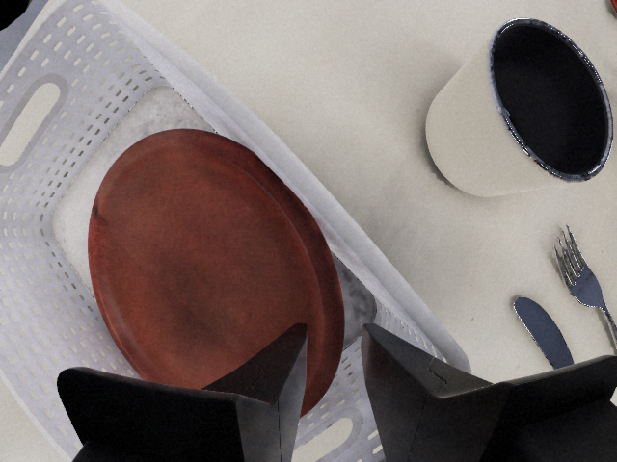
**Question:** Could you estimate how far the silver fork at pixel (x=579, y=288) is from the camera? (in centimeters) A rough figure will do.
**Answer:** 16 cm.

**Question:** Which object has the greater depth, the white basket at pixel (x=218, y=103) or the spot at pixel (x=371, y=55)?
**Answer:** The spot at pixel (x=371, y=55).

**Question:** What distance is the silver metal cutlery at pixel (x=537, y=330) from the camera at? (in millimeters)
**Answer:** 160 mm.

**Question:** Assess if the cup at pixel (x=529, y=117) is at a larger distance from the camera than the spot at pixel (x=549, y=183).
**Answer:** Yes.

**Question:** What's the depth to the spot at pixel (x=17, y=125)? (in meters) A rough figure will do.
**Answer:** 0.17 m.

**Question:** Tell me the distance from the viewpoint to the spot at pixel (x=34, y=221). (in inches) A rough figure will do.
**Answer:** 6 in.

